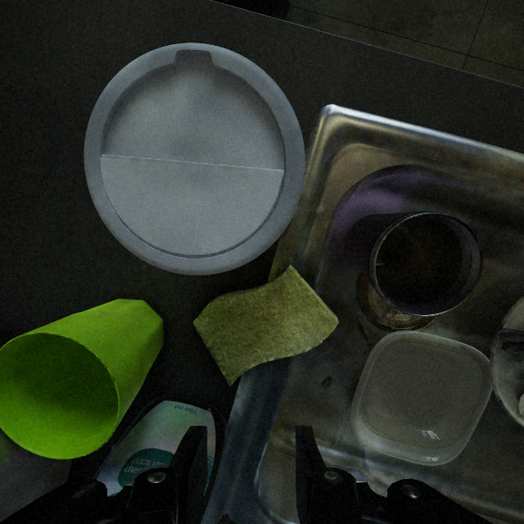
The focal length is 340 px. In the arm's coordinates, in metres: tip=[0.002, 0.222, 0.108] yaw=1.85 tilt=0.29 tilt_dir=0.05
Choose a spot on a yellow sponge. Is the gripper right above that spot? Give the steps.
Yellow sponge: at (273, 335)
Spot straight below the gripper: (268, 320)
Error right in the picture ≈ 0.003 m
Error up in the picture ≈ -0.013 m
Picture right, in the arm's axes = (cos(yaw), sin(yaw)) = (cos(1.85), sin(1.85)) = (-0.276, 0.961)
Picture up, in the arm's axes = (-sin(yaw), cos(yaw)) = (-0.961, -0.276)
Move = error right * picture right + error up * picture up = 0.003 * (-0.276, 0.961) + (-0.013) * (-0.961, -0.276) = (0.012, 0.006) m
New position = tip + move = (0.002, 0.222) + (0.012, 0.006) = (0.014, 0.228) m
Length of the move = sqrt(0.012^2 + 0.006^2) = 0.013 m
Lined up (within 0.02 m)? 0.013 < 0.02, so yes
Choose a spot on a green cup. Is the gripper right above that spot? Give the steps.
Green cup: at (101, 370)
Spot straight below the gripper: (268, 320)
Error right in the picture ≈ -0.147 m
Error up in the picture ≈ -0.046 m
Picture right, in the arm's axes = (cos(yaw), sin(yaw)) = (cos(1.85), sin(1.85)) = (-0.276, 0.961)
Picture up, in the arm's axes = (-sin(yaw), cos(yaw)) = (-0.961, -0.276)
Move = error right * picture right + error up * picture up = -0.147 * (-0.276, 0.961) + (-0.046) * (-0.961, -0.276) = (0.085, -0.129) m
New position = tip + move = (0.002, 0.222) + (0.085, -0.129) = (0.087, 0.093) m
Length of the move = sqrt(0.085^2 + (-0.129)^2) = 0.154 m
Lined up (within 0.02 m)? 0.154 >= 0.02, so no
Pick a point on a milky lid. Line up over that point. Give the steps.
Milky lid: at (425, 425)
Spot straight below the gripper: (268, 320)
Error right in the picture ≈ 0.194 m
Error up in the picture ≈ -0.182 m
Picture right, in the arm's axes = (cos(yaw), sin(yaw)) = (cos(1.85), sin(1.85)) = (-0.276, 0.961)
Picture up, in the arm's axes = (-sin(yaw), cos(yaw)) = (-0.961, -0.276)
Move = error right * picture right + error up * picture up = 0.194 * (-0.276, 0.961) + (-0.182) * (-0.961, -0.276) = (0.121, 0.237) m
New position = tip + move = (0.002, 0.222) + (0.121, 0.237) = (0.123, 0.459) m
Length of the move = sqrt(0.121^2 + 0.237^2) = 0.266 m
Lined up to begin with (within 0.02 m)? 0.266 >= 0.02, so no
